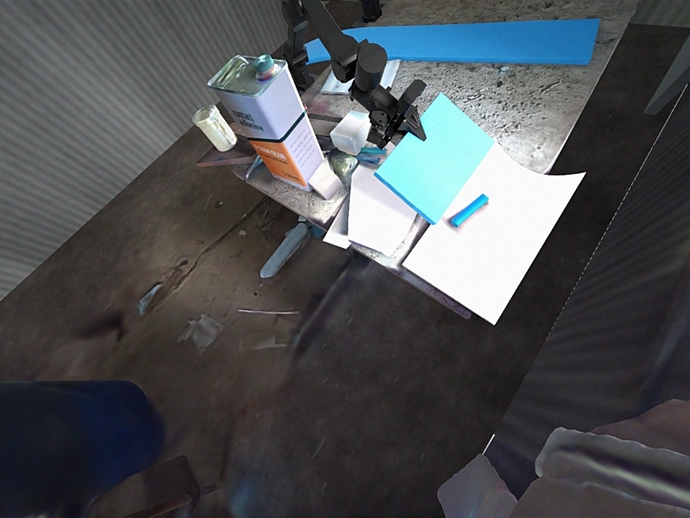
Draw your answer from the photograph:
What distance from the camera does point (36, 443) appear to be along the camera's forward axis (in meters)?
1.10

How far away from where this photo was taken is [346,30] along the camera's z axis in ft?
3.55

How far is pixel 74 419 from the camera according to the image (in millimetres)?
1259

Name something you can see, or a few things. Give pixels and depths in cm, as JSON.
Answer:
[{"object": "glue tin", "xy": [292, 136], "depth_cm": 61.6}, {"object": "wooden plank", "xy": [243, 152], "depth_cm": 87.8}, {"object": "long blue foam strip", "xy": [427, 48], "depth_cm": 89.1}, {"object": "thick blue foam block", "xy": [450, 156], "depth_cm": 60.0}, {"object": "pale foam block", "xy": [322, 175], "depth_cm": 73.0}]

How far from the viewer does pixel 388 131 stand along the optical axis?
60.9cm

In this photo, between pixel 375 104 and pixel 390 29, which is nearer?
pixel 375 104

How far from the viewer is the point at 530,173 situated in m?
0.61

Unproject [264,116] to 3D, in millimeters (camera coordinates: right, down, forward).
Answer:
(-173, -307, 544)

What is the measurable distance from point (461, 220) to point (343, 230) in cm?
29.2

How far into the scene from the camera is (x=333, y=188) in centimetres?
72.2

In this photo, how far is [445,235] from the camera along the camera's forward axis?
1.958 ft

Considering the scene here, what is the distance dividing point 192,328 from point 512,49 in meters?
2.22

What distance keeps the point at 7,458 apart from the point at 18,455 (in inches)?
1.27

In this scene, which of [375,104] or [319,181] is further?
[319,181]

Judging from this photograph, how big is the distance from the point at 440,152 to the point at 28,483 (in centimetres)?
200.1

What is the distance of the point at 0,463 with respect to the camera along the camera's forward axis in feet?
3.26

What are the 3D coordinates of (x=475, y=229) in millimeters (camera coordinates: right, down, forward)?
(305, -70, 587)

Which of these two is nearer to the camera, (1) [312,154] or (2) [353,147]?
(1) [312,154]
